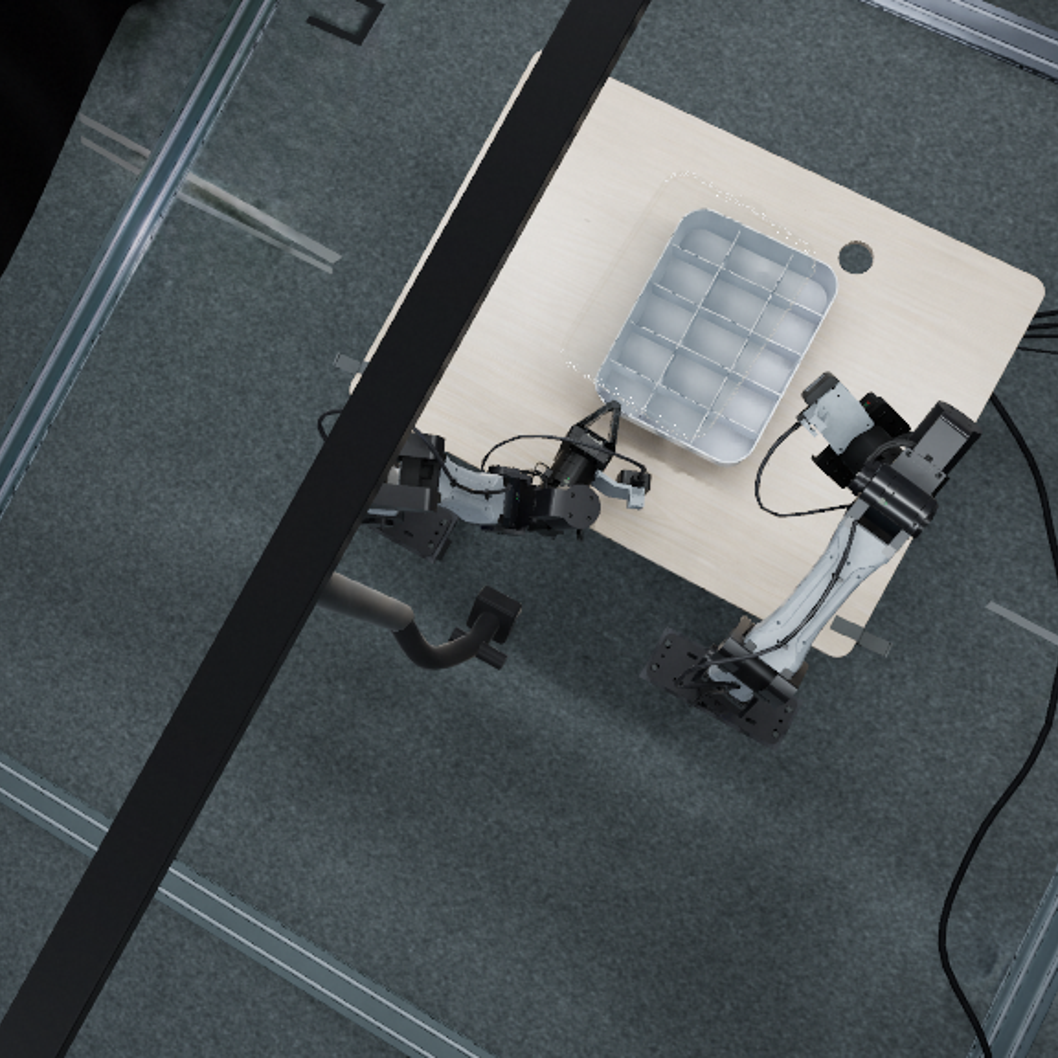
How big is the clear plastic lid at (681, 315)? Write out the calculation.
Physical size ≈ 32.6 cm
Edge pixels: (621, 409), (754, 201)
Apparent size = sqrt((754 - 621)^2 + (409 - 201)^2) = 247 px
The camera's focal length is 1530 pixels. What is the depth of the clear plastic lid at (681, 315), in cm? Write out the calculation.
Distance from the camera = focal length * physical size / apparent size = 1530 * 32.6 / 247 = 201.9 cm
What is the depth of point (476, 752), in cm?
275.4
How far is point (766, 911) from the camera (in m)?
2.647
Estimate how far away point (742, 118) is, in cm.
281.0
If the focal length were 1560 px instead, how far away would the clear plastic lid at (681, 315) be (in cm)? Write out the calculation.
Distance from the camera = focal length * physical size / apparent size = 1560 * 32.6 / 247 = 205.9 cm
